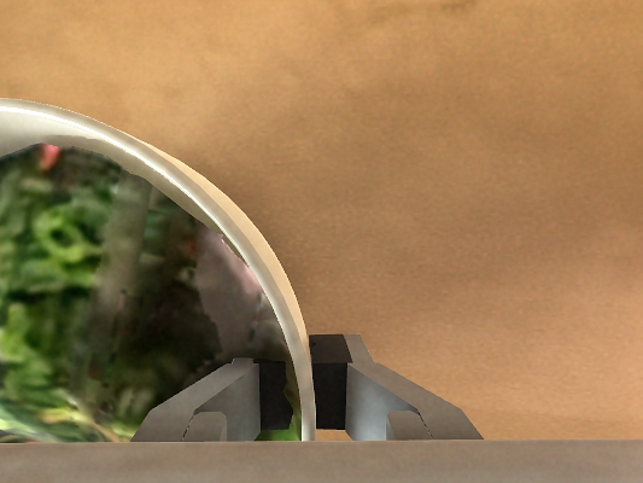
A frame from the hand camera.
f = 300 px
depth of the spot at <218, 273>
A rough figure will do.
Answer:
approximately 3 inches
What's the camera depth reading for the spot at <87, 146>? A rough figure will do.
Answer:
approximately 3 inches
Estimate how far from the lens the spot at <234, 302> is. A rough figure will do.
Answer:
approximately 3 inches
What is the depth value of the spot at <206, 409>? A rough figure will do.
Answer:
approximately 2 inches
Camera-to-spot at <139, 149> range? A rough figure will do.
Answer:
approximately 2 inches
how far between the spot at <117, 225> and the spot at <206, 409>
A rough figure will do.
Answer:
approximately 2 inches
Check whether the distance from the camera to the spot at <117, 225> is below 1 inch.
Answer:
nope
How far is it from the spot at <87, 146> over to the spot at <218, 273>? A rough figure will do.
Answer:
approximately 2 inches
